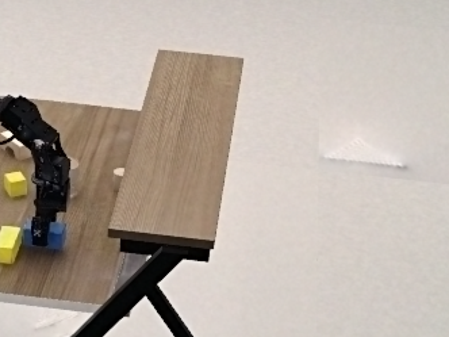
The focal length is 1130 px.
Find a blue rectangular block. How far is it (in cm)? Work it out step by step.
Position in the image: (54, 234)
Endpoints: (51, 248), (54, 222)
Apparent span = √((54 - 51)² + (248 - 222)²) = 26 px
True span ≈ 4.1 cm
Distance from the camera = focal length × true span / apparent span = 1130 × 4.1 / 26 = 178.2 cm
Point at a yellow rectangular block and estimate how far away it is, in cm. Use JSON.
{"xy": [8, 236], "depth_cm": 170.8}
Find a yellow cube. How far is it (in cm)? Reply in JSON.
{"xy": [14, 187], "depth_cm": 185.3}
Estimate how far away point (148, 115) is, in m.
1.857
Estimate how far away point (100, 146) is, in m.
2.030
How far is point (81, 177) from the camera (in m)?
1.930
